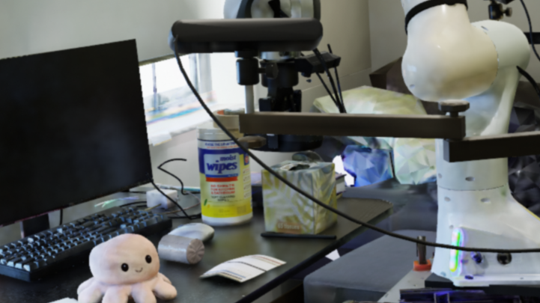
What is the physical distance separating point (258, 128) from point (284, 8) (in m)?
0.943

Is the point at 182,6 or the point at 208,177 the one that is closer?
the point at 208,177

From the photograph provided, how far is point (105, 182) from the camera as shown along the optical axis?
263.4 centimetres

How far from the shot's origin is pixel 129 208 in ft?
8.939

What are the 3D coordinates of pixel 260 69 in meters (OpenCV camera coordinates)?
(-0.011, -0.093, 1.444)

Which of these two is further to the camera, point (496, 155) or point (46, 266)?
point (46, 266)

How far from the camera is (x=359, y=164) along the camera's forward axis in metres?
4.234

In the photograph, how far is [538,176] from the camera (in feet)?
12.854

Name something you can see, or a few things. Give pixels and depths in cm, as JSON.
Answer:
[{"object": "black keyboard", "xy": [76, 249], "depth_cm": 245.0}, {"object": "thin black stick", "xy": [287, 236], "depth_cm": 255.5}, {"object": "cylinder", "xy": [192, 254], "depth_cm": 239.3}]

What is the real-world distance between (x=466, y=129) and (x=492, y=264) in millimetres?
209

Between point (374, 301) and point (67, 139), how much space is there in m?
1.009

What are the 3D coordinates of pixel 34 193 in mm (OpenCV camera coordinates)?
(-452, 81, 2456)

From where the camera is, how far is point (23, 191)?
2.431 m

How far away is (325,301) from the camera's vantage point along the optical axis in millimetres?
3267

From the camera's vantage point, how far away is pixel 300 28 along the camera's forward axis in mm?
1437

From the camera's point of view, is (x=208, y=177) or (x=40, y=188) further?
(x=208, y=177)

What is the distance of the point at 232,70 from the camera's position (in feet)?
13.325

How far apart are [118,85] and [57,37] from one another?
654 mm
